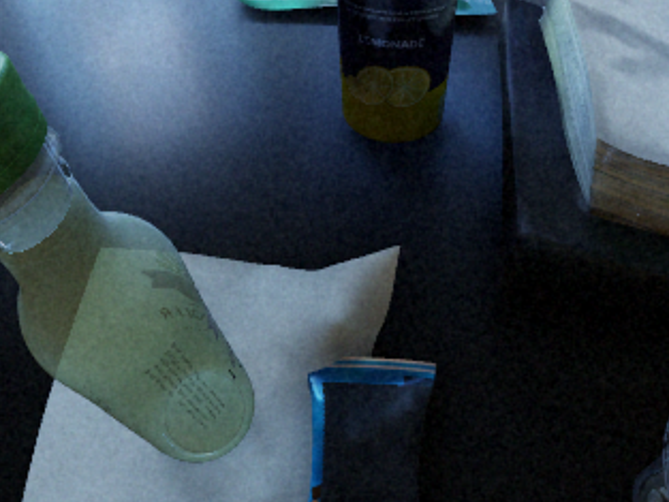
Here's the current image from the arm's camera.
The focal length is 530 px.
At what distance from the camera does the black napkin holder located at x=580, y=257 appear?
1. 197mm 2. 97mm 3. 48mm
1
is the spot at x=189, y=255 more distant from the lens than the spot at x=629, y=496
1. No 2. Yes
2
Work out how far the spot at x=375, y=184 is from the camera's viewpoint.
1. 412mm 2. 270mm 3. 177mm
2
State how much farther from the camera the spot at x=114, y=144 is than the spot at x=648, y=297.
1. 102mm 2. 181mm 3. 324mm 4. 57mm
1
